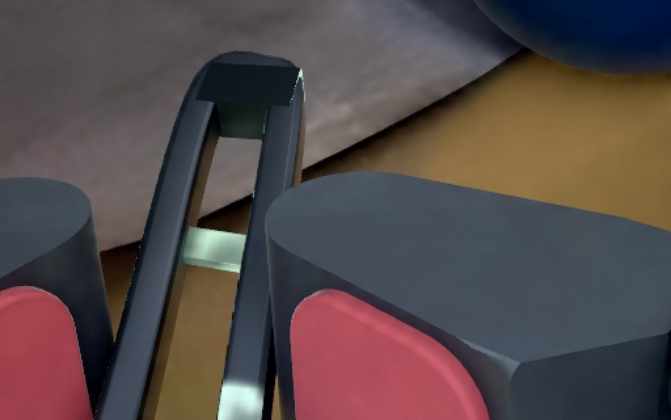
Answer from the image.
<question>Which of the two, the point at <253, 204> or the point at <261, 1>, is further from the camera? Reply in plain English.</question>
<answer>Looks like the point at <261, 1>.</answer>
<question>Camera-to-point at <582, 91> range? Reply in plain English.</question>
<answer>Around 13.0 in.</answer>
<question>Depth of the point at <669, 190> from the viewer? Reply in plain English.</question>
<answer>Roughly 12.1 in.</answer>
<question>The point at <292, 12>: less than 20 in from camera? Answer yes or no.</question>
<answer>Yes</answer>
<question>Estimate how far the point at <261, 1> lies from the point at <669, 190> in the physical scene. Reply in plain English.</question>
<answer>It comes to 5.9 in.</answer>
